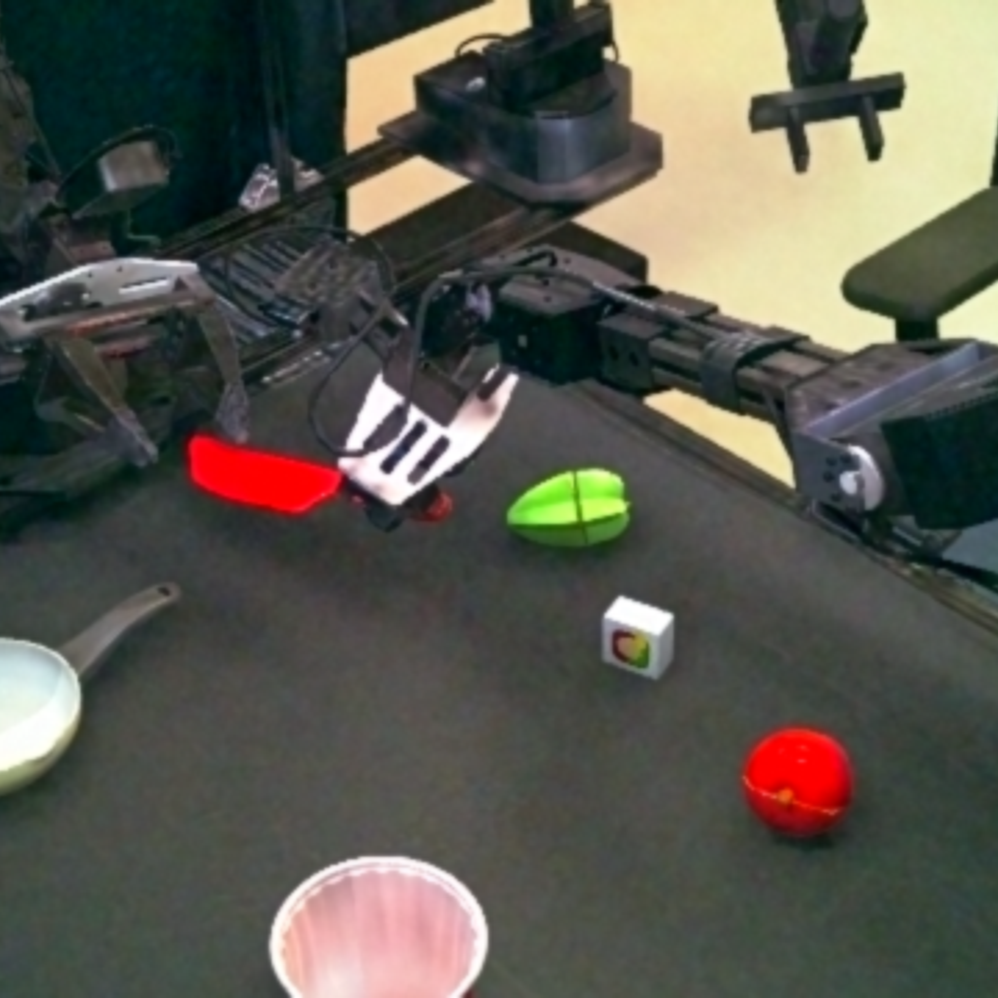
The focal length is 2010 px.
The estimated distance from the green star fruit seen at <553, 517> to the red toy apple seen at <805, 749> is twenty-eight centimetres.
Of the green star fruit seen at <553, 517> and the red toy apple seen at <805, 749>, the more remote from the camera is the green star fruit.
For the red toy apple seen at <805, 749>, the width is five centimetres.
